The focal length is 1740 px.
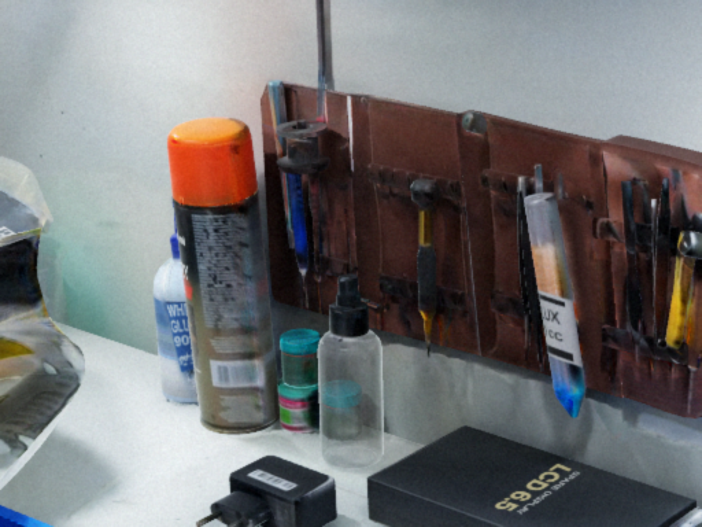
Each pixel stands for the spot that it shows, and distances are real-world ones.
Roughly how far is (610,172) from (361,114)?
0.192m

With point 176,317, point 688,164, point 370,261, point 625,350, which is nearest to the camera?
point 688,164

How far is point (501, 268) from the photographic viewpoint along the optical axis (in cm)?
103.6

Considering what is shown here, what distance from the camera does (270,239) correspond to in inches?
46.01

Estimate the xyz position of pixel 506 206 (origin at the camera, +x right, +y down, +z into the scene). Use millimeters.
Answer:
(91, -33, 1020)

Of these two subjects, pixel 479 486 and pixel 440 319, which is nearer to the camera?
pixel 479 486

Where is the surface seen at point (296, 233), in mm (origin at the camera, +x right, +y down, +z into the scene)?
(-35, -19, 1126)

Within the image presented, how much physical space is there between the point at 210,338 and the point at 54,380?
0.118 m

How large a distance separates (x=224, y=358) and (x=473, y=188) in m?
0.218

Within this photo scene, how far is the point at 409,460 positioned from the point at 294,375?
0.425ft

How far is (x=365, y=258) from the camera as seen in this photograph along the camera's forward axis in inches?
43.60

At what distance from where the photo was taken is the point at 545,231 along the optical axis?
0.970 metres

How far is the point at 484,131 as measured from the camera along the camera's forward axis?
101.3cm

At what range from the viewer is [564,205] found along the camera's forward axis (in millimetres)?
990

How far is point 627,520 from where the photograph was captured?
0.962 m

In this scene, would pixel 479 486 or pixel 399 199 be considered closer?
pixel 479 486

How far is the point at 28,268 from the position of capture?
1.030m
